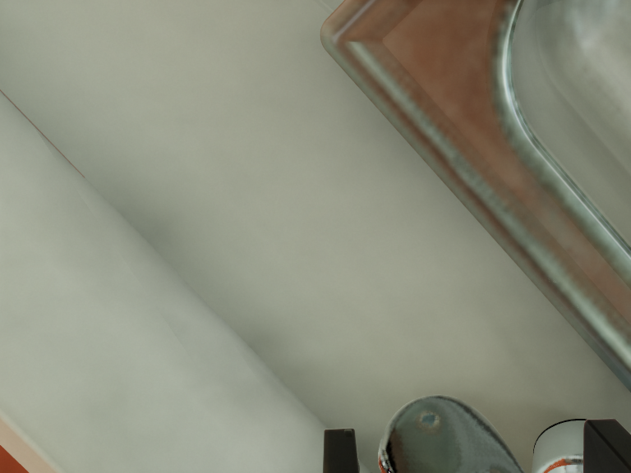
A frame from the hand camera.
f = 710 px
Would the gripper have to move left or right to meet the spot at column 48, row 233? Left.
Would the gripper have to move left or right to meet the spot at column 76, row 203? Left.
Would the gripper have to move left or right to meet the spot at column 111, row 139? Left.
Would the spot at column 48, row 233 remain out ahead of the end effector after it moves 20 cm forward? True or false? False.
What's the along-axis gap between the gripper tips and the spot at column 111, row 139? 14.3 cm.
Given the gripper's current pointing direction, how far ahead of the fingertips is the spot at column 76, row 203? 14.2 cm.
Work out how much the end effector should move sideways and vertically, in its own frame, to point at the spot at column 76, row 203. 13.7 cm to the left, then 4.4 cm up.
